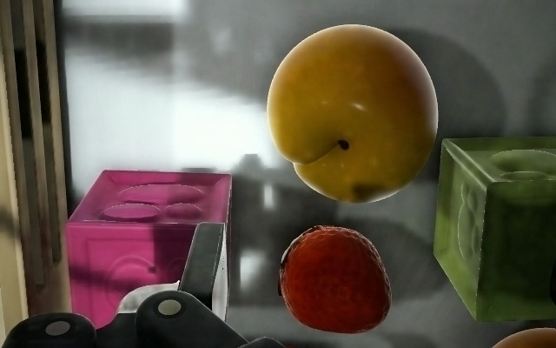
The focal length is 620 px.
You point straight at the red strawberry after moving 0.006 m to the left and 0.039 m down.
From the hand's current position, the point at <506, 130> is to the right.
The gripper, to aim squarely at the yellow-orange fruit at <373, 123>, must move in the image up.
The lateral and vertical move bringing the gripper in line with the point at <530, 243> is 0.060 m to the right and 0.023 m down.
